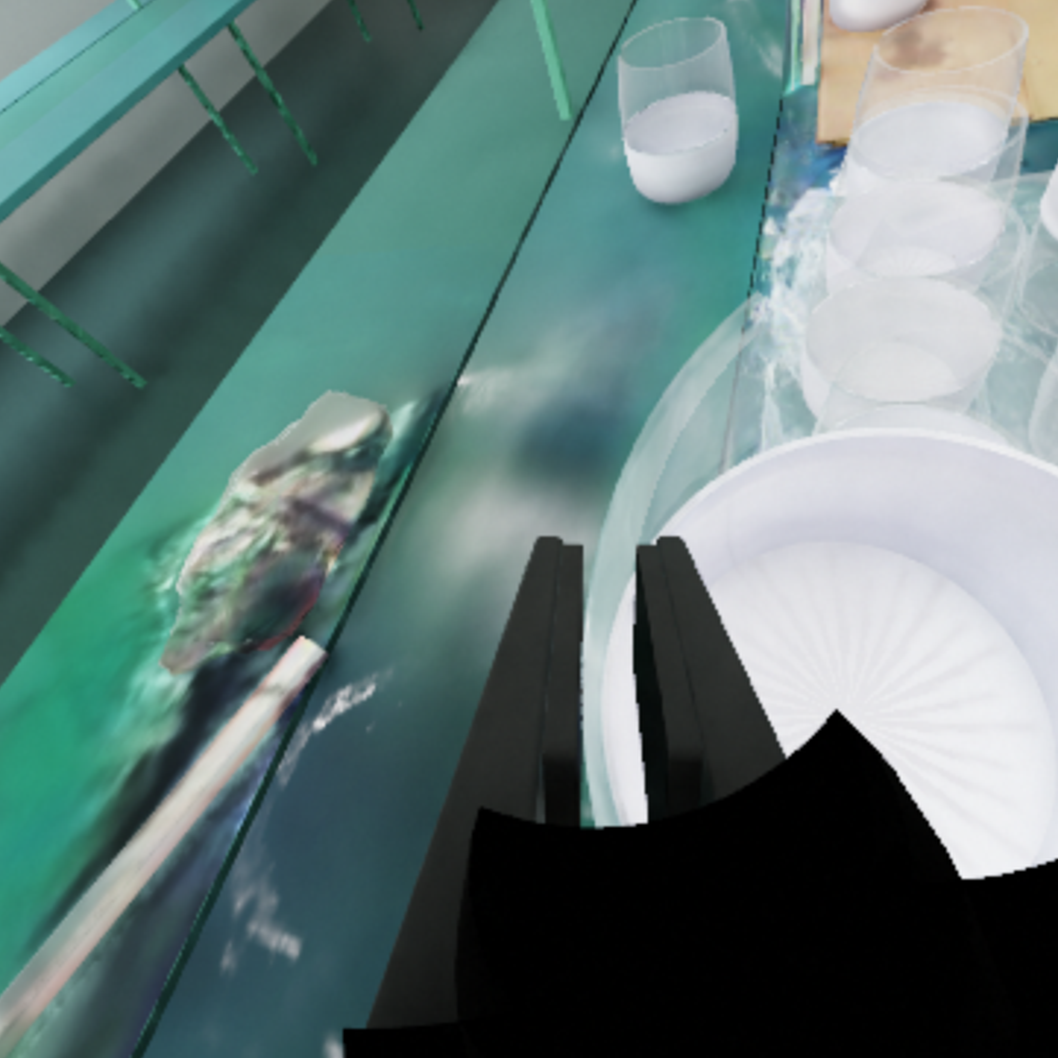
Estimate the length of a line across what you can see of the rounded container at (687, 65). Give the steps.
Actual size ≈ 15.3 cm
Opposite edges: (621, 109), (735, 109)
Size in the image = 735 - 621 = 114 px
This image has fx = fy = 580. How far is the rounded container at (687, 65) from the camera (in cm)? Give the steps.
Distance = focal length * actual size / size in the image = 580 * 15.3 / 114 = 77.8 cm
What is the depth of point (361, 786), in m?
0.516
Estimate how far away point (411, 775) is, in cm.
51.2
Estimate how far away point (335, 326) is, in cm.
89.7
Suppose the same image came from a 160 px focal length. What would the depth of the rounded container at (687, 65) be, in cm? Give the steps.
Distance = focal length * actual size / size in the image = 160 * 15.3 / 114 = 21.5 cm
